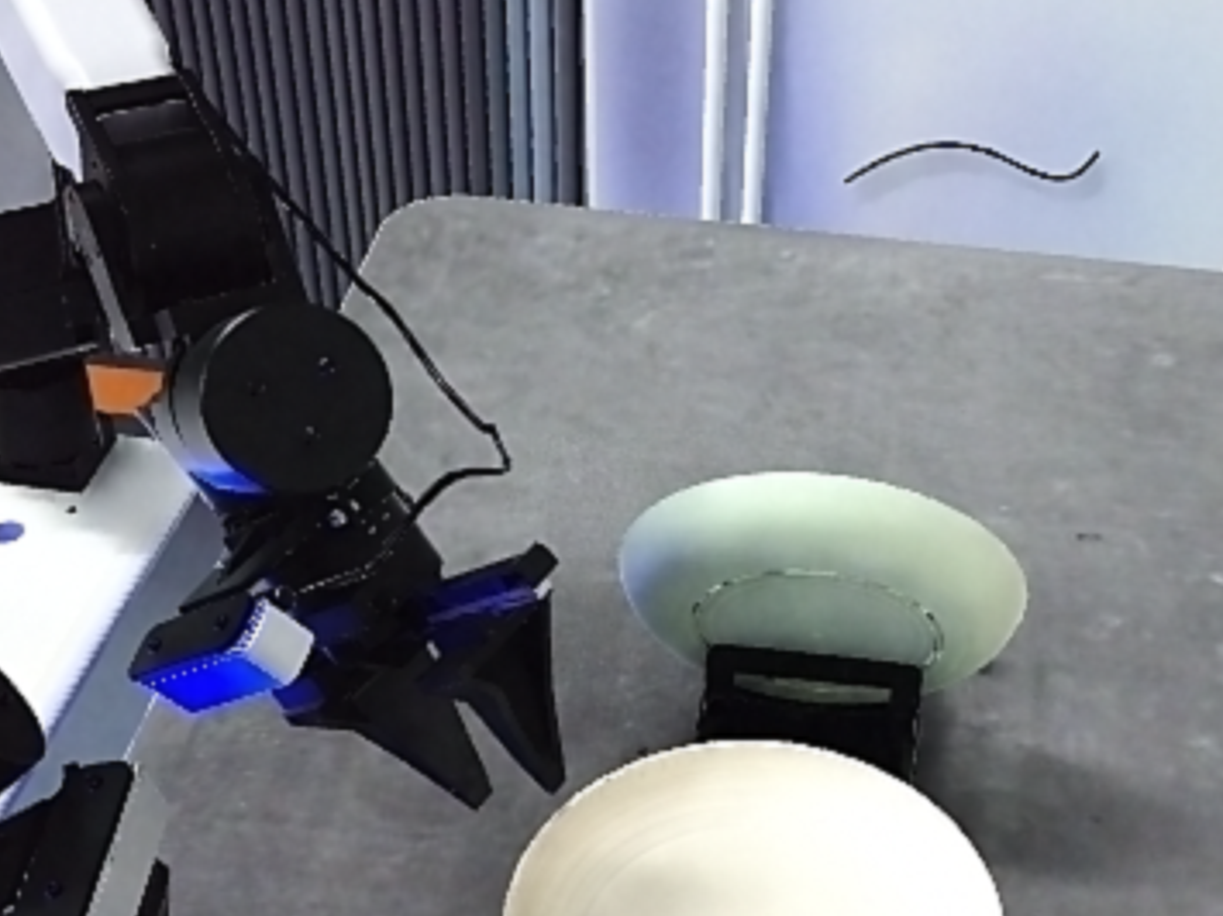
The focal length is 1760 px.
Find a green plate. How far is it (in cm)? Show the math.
Location: (735, 545)
Endpoints: (620, 556), (1026, 601)
Apparent size = √((1026 - 620)² + (601 - 556)²) = 408 px
Physical size ≈ 19.0 cm
Distance from the camera = focal length · physical size / apparent size = 1760 · 19.0 / 408 = 82.0 cm
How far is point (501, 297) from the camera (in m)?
1.205
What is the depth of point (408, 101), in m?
2.085
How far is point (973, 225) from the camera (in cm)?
203.0
